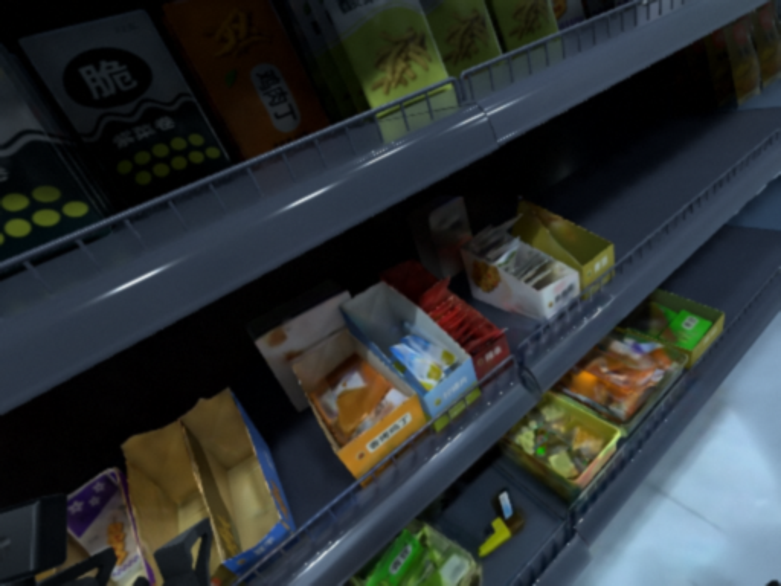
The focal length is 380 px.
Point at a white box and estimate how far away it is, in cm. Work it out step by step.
Pixel: (296, 316)
Endpoints: (271, 369), (346, 322)
Size in pixels = √((346 - 271)² + (369 - 322)²) = 89 px
True size ≈ 13.4 cm
Distance = focal length · true size / size in pixels = 380 · 13.4 / 89 = 57.2 cm
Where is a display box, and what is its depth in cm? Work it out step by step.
Pixel: (258, 489)
Endpoints: (210, 399), (262, 556)
Size in pixels = √((262 - 210)² + (556 - 399)²) = 165 px
True size ≈ 21.3 cm
Distance = focal length · true size / size in pixels = 380 · 21.3 / 165 = 49.1 cm
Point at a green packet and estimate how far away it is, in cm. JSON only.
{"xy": [438, 545], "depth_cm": 69.2}
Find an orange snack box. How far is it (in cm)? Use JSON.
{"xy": [356, 453], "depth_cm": 46.1}
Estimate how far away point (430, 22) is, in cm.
62.9
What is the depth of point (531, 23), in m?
0.70
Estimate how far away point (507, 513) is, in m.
0.74
